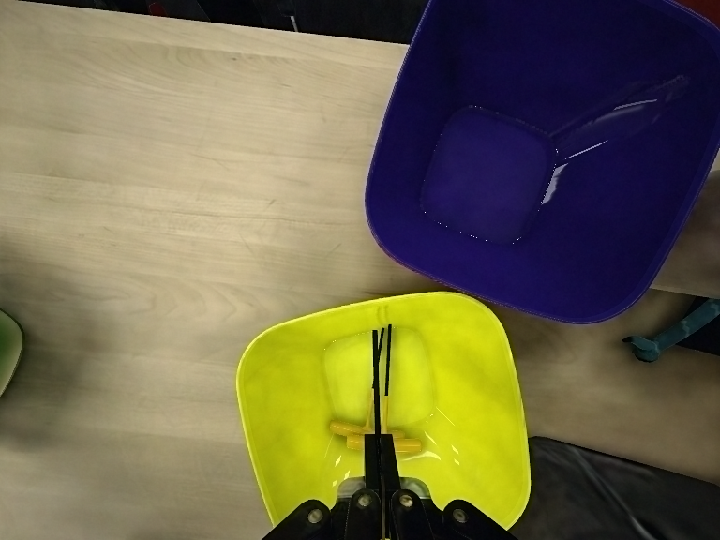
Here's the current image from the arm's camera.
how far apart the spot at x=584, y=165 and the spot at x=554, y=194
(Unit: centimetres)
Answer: Estimated: 3 cm.
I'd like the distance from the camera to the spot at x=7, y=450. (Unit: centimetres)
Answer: About 29 cm from the camera.
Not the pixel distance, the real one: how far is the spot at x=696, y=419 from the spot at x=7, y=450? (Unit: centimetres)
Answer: Best guess: 72 cm.
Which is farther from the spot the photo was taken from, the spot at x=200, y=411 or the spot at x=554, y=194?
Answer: Probably the spot at x=200, y=411.
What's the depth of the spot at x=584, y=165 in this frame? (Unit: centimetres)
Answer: The depth is 22 cm.
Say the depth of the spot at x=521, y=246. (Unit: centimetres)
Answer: Depth: 24 cm.
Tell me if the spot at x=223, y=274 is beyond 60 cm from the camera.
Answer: nope
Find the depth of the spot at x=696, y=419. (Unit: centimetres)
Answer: About 28 cm.
